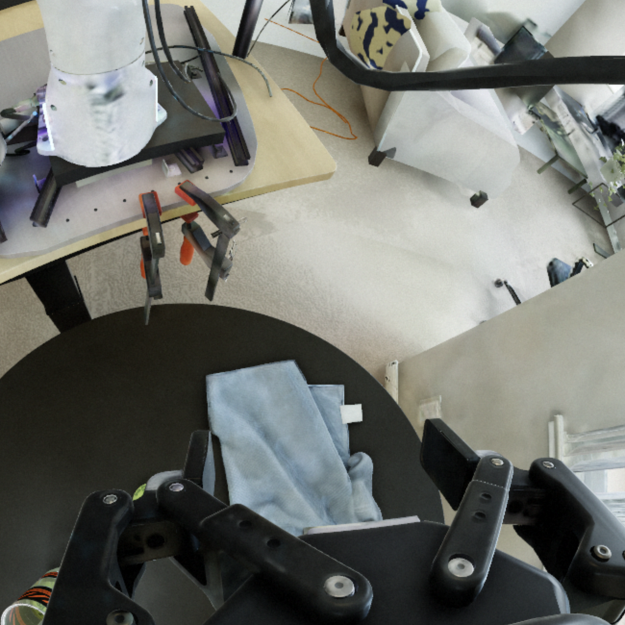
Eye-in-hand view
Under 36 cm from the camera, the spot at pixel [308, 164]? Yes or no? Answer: No
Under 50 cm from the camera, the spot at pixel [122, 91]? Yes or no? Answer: Yes
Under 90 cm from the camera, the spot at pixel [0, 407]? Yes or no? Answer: Yes
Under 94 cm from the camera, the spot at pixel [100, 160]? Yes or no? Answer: Yes
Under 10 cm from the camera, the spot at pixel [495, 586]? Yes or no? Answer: Yes
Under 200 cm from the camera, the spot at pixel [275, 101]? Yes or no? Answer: Yes
